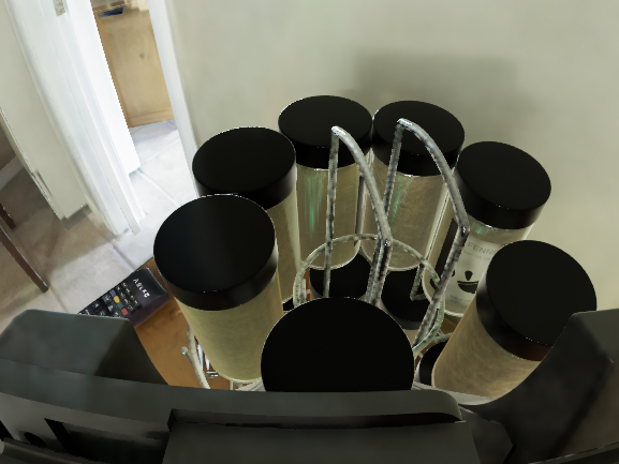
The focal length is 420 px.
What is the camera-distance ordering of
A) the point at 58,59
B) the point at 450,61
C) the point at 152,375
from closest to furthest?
the point at 152,375 < the point at 450,61 < the point at 58,59

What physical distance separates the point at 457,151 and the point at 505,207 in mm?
39

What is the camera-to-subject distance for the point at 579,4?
16.4cm

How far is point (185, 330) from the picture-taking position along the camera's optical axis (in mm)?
383

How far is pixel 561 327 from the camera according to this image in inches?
4.75

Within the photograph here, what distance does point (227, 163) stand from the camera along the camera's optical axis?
173 millimetres

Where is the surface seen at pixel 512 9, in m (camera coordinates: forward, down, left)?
(0.193, -0.123, -0.112)

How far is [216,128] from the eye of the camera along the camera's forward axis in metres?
0.505

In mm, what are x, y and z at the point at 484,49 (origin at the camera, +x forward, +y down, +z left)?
(222, -109, -104)

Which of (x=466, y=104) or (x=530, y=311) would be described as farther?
(x=466, y=104)

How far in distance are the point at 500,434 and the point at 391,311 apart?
20.5 centimetres

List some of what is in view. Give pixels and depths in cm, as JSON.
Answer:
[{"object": "seasoning rack", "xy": [374, 284], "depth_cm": 13.7}]

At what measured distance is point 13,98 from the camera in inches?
44.75

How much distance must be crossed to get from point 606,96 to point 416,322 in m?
0.182

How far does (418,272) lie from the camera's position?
0.717ft

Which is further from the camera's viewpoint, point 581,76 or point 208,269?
point 581,76

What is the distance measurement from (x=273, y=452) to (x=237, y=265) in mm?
107

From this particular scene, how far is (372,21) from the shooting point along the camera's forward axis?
26.3 centimetres
